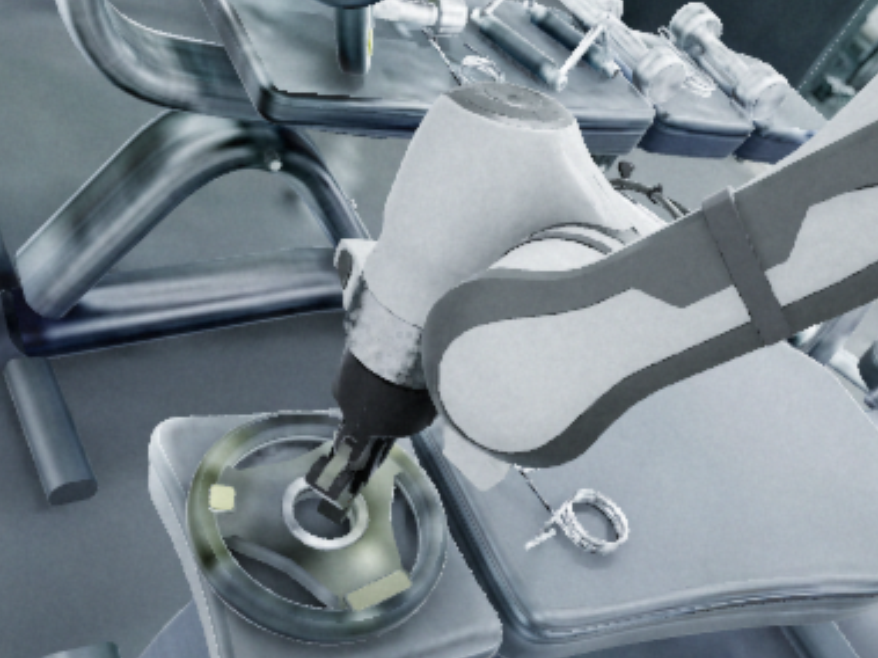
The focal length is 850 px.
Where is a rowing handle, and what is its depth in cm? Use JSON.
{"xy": [536, 56], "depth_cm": 122.8}
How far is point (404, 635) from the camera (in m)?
0.65
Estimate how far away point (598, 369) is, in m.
0.36
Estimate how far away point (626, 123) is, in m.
1.29
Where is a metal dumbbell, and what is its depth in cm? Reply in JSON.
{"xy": [666, 68], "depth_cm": 130.4}
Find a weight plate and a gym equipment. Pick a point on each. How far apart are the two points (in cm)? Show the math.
Weight plate: pixel (218, 522), depth ≈ 63.2 cm
Gym equipment: pixel (439, 12), depth ≈ 115.9 cm
Gap in the image plane ≈ 64.7 cm
Depth gap = 115.9 - 63.2 = 52.7 cm
Straight-line distance = √(gap in the image plane² + depth gap²) = √(64.7² + 52.7²) = 83.4 cm
